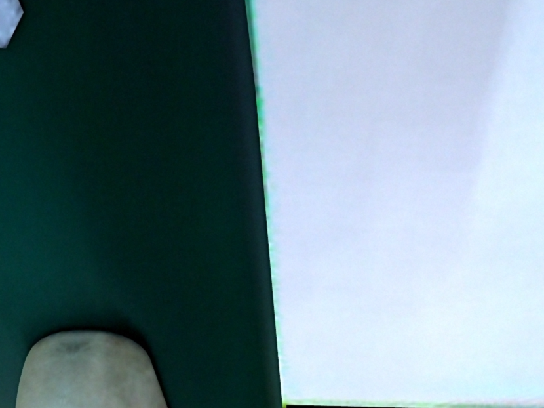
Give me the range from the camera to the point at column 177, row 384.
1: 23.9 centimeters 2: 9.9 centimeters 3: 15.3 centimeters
1

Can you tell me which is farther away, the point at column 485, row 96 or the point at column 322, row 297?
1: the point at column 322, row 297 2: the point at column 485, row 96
1

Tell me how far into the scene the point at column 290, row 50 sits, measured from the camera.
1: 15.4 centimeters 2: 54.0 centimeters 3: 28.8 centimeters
1

